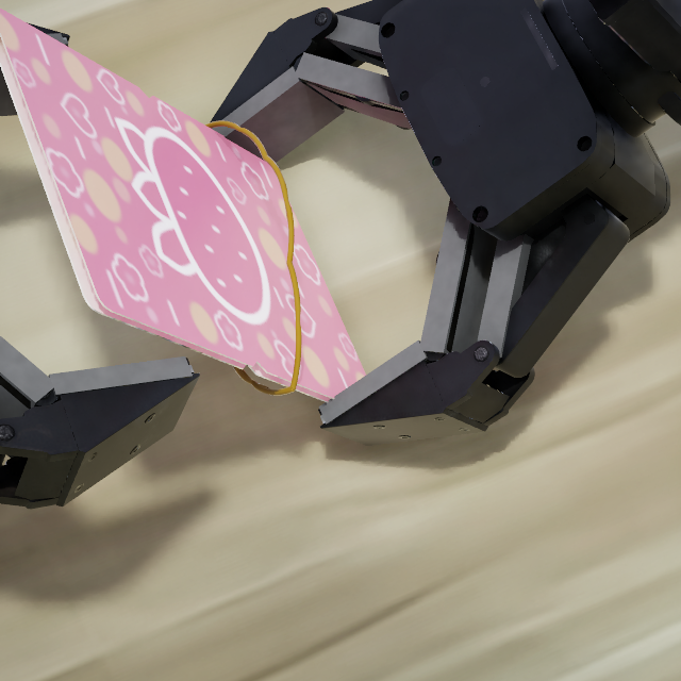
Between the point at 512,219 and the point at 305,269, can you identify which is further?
the point at 305,269

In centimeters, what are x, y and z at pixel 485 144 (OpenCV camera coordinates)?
(4.0, -5.4, 48.7)

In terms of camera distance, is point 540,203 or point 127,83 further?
point 127,83

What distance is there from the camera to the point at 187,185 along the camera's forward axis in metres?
0.507

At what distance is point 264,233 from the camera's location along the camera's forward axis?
1.759 feet

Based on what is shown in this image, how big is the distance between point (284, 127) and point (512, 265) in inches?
4.11

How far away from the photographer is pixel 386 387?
50.1 cm

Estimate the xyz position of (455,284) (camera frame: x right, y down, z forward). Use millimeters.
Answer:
(32, -16, 497)

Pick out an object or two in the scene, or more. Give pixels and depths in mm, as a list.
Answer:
- thin brown-orange cord (255, 139): 527 mm

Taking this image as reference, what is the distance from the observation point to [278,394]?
492 mm

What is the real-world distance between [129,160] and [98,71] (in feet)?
0.109

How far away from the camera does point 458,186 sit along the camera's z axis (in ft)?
1.604

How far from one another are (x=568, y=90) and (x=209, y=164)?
0.114 m

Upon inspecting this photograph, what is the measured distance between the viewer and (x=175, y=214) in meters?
0.488

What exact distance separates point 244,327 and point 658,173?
127 millimetres

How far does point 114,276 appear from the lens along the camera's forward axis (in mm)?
436

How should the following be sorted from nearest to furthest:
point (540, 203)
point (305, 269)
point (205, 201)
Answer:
point (540, 203) → point (205, 201) → point (305, 269)

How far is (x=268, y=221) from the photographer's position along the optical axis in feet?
1.787
